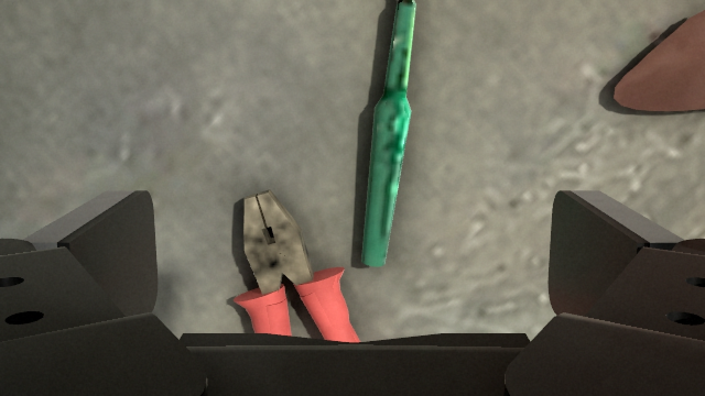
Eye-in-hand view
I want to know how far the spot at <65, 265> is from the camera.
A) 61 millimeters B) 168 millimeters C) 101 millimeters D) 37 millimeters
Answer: A
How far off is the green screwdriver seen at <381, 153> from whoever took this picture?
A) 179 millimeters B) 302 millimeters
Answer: B
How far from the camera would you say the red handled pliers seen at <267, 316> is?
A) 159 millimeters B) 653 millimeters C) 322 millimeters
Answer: C
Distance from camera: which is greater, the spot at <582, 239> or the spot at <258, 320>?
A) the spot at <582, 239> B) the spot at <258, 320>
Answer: B
